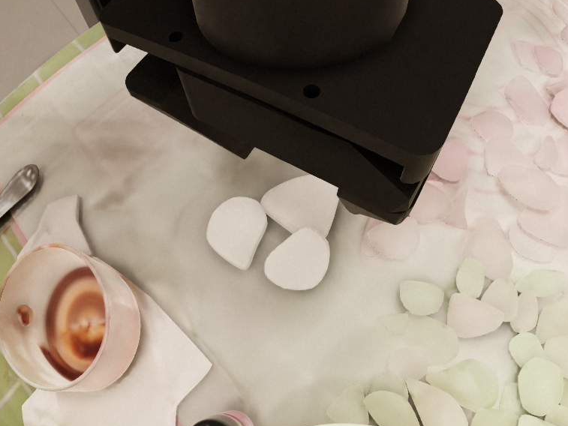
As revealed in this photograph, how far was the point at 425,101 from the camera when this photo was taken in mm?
92

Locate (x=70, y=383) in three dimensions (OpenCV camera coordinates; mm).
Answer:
(-91, 69, 160)

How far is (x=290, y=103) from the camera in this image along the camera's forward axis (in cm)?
9.6

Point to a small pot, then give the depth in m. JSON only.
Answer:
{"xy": [45, 336], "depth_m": 0.204}

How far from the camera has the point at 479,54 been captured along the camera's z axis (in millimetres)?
98

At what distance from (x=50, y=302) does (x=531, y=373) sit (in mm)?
252

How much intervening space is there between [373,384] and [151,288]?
121 millimetres

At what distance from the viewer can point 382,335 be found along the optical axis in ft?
0.668

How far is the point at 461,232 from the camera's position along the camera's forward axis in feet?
0.727

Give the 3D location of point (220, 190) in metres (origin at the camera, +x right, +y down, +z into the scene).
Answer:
(-0.035, -0.013, 0.241)

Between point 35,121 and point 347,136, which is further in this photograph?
point 35,121

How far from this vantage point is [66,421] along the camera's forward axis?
193 mm

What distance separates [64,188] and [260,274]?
0.136 meters

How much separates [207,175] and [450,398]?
17.3cm

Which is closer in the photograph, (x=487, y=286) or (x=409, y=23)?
(x=409, y=23)

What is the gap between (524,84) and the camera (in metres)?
0.259

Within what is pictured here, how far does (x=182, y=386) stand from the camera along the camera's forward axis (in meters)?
0.198
